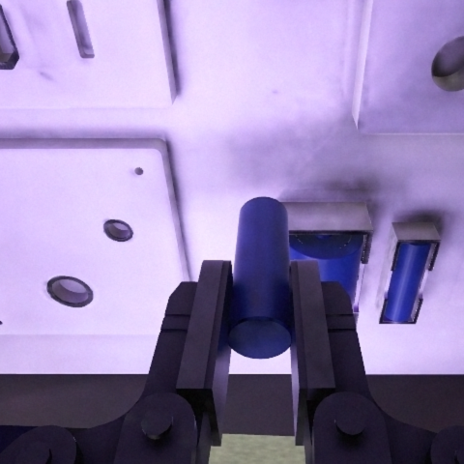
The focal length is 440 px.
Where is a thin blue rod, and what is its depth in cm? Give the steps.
Position in the image: (403, 303)
Opposite edges: (391, 276), (419, 284)
Size in pixels = √((419 − 391)² + (284 − 276)²) = 29 px
True size ≈ 1.3 cm
Depth = focal length × true size ÷ size in pixels = 440 × 1.3 ÷ 29 = 19.7 cm
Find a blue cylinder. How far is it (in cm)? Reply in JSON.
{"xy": [268, 301], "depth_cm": 10.3}
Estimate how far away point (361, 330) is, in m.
0.24
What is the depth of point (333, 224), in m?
0.18
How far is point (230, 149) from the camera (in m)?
0.17
